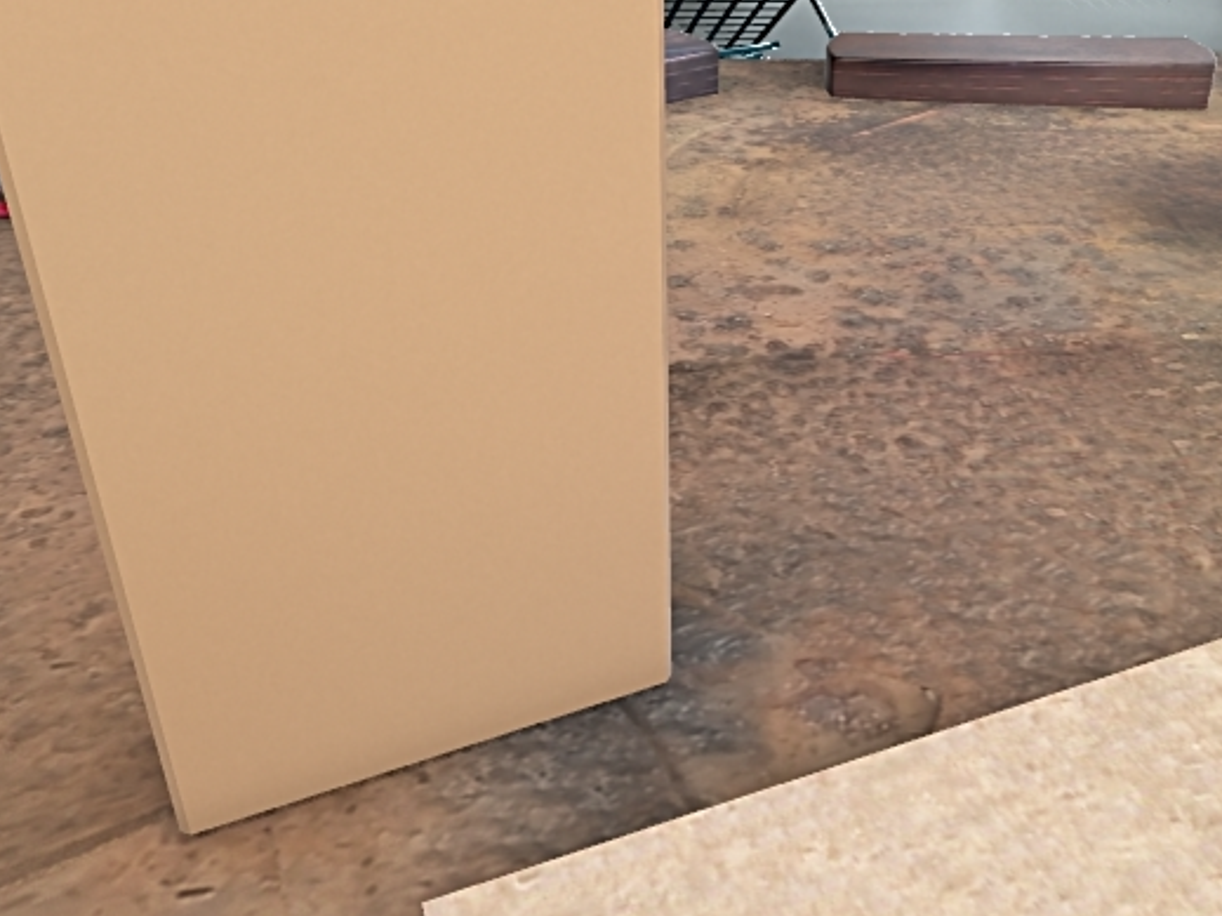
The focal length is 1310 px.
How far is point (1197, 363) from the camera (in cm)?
46.4
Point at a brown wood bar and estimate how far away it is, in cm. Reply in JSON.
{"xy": [1096, 83], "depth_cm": 69.5}
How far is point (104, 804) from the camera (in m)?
0.291
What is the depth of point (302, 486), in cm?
25.4
